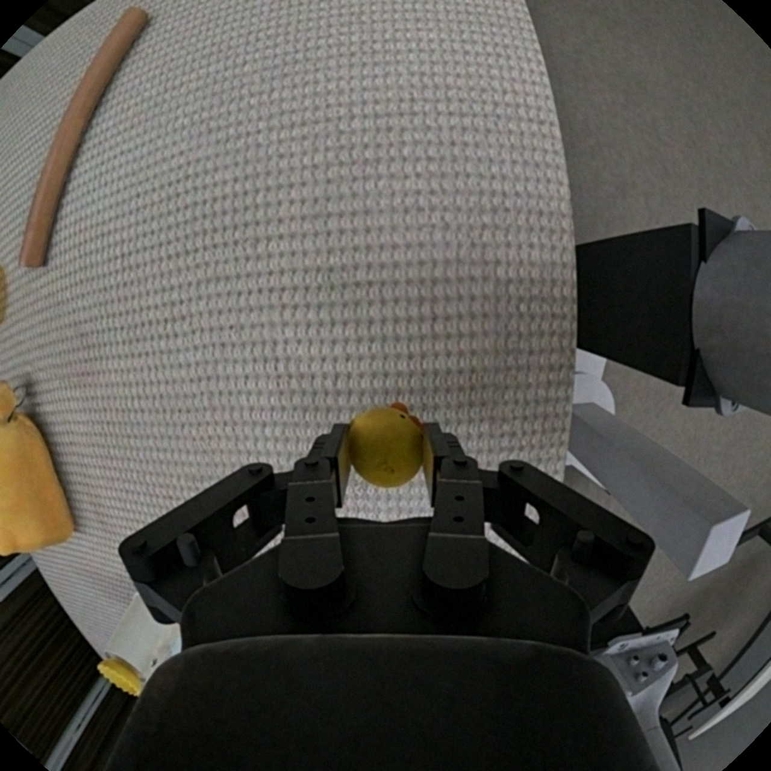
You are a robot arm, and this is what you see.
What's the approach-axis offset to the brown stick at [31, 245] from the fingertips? 6.5 cm
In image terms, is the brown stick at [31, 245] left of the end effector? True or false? true
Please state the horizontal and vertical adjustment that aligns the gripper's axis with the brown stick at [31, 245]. left: 31.8 cm, up: 14.1 cm
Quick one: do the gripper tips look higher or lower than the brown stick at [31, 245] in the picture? lower
